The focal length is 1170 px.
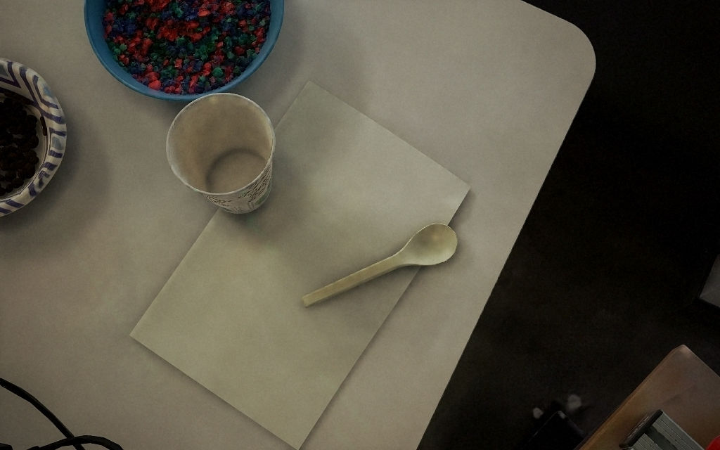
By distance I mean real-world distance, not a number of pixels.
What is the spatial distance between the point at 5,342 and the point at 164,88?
0.865 feet

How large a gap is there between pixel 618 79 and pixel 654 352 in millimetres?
575

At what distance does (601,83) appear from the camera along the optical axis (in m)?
1.35

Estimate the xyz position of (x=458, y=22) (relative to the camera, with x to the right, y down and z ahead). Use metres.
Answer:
(0.092, -0.189, 1.089)

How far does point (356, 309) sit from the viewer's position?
102.8 centimetres

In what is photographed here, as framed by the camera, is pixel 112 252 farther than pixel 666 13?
No

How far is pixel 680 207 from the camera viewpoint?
5.201ft

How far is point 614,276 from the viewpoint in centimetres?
179.8

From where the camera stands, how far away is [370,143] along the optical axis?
1.06m

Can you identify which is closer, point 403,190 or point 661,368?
point 661,368

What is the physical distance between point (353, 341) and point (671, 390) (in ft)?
0.89

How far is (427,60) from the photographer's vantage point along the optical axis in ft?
3.54

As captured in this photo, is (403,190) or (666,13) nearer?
(403,190)

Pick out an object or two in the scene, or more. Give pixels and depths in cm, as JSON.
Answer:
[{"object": "coffee bean", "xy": [26, 171], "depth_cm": 104.9}, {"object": "cream plastic spoon", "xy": [439, 238], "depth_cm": 103.8}, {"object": "paper cup", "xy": [215, 136], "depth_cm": 101.7}, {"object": "blue bowl", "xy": [100, 46], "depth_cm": 102.3}]

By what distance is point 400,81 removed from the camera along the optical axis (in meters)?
1.08

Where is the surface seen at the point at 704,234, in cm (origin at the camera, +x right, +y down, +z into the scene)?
(48.7, 1.3, 164.3)

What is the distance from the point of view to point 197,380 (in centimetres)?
101.3

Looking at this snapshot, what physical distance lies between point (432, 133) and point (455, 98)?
0.04m
